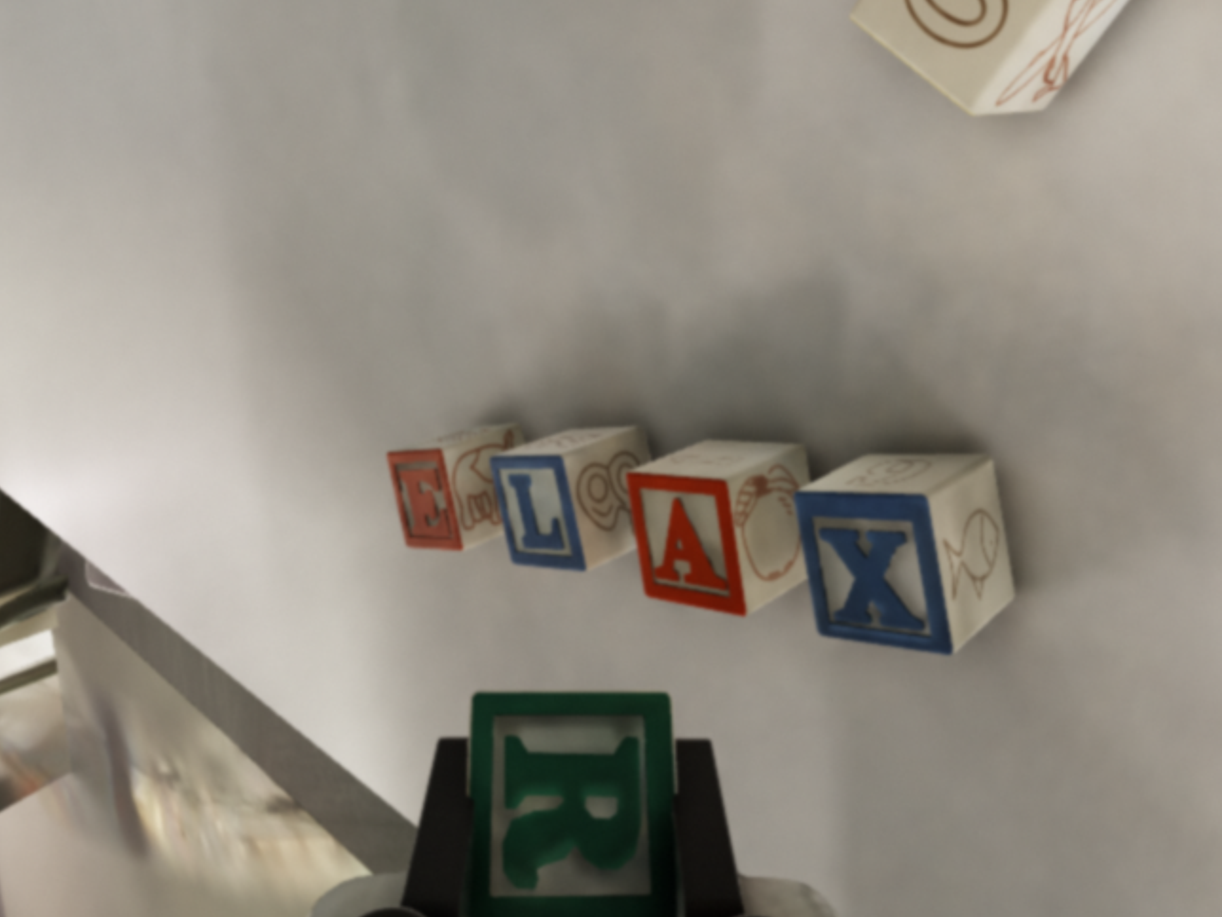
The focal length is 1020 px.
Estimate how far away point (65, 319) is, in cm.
59.7
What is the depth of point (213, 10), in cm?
40.4
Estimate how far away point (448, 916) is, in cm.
12.2
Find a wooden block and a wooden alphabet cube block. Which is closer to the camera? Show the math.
Wooden block: at (934, 530), depth ≈ 18.0 cm
Wooden alphabet cube block: at (594, 802), depth ≈ 14.3 cm
Comparison: 14.3 < 18.0
Closer: wooden alphabet cube block
